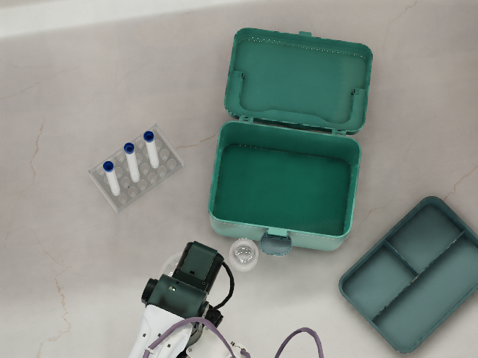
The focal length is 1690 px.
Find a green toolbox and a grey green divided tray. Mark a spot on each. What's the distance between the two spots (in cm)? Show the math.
Green toolbox: at (312, 168), depth ≈ 263.5 cm
Grey green divided tray: at (422, 290), depth ≈ 259.5 cm
Gap in the image plane ≈ 25.0 cm
Depth gap = 263.5 − 259.5 = 4.0 cm
Total distance = √(gap in the image plane² + depth gap²) = √(25.0² + 4.0²) = 25.3 cm
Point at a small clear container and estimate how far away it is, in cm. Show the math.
Location: (238, 251)
Edge pixels: (229, 254), (258, 254)
Apparent size = 258 − 229 = 29 px
Physical size ≈ 4.3 cm
Depth = focal length × physical size / apparent size = 1690 × 4.3 / 29 = 250.6 cm
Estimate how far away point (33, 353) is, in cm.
256.5
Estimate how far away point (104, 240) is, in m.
2.606
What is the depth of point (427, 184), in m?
2.635
